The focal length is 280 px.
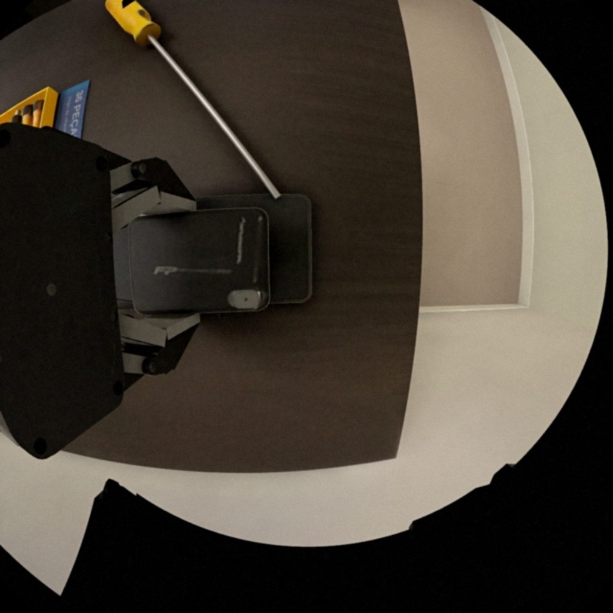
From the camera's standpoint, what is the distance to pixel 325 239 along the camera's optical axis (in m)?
0.189

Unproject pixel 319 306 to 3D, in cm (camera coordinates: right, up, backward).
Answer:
(0.9, 0.0, -19.7)

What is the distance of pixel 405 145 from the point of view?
0.183 m

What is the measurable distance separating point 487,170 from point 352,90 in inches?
46.59

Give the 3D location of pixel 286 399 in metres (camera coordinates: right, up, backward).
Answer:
(-0.015, -0.071, -0.208)

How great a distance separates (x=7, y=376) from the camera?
34 millimetres

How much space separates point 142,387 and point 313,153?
0.704ft

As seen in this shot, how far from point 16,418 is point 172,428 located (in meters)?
0.187

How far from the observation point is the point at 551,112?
702 millimetres

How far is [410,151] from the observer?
0.185 m

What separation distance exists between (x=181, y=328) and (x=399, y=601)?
0.478 feet

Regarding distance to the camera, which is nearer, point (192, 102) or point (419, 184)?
point (192, 102)

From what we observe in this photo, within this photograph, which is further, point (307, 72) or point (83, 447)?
point (83, 447)

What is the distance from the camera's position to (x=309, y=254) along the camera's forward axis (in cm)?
18.1

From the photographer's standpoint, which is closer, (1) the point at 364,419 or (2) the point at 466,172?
(1) the point at 364,419

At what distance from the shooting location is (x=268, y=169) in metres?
0.174

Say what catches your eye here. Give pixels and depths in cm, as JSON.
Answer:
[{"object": "large yellow screwdriver", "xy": [147, 36], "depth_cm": 12.0}]

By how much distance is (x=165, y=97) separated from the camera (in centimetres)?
14.9
